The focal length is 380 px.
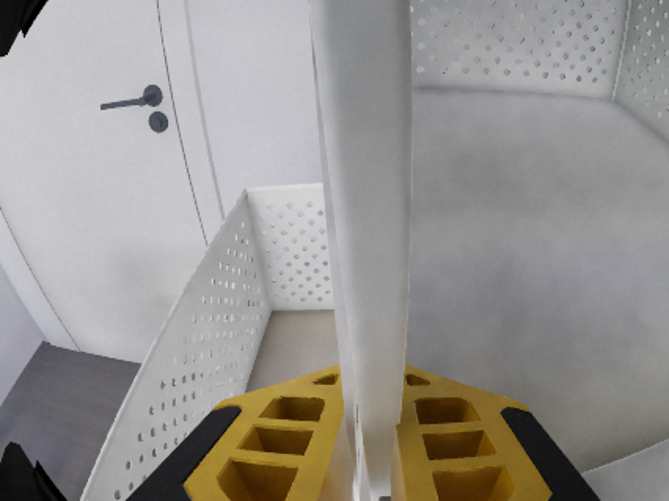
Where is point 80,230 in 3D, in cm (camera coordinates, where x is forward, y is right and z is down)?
(100.2, -78.0, -6.1)

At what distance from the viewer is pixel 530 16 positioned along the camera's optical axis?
32.2cm

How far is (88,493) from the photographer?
17.7 centimetres

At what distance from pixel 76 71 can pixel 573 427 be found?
41.49 inches

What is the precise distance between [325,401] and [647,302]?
166 millimetres

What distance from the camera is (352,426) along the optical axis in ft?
0.22

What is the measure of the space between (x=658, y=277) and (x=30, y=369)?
2.05 metres

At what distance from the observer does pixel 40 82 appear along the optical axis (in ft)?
2.38

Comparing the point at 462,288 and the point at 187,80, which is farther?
the point at 187,80

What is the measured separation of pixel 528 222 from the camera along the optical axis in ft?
0.63

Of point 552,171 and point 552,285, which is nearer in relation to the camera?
point 552,285

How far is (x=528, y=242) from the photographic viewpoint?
180 millimetres

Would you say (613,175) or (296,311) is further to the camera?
(296,311)

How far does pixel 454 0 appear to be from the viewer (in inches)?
12.57

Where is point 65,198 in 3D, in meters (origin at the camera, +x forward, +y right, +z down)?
(0.938, -0.800, -0.151)

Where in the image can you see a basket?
(435, 244)

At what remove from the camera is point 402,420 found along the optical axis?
63 mm

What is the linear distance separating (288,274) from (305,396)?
468mm
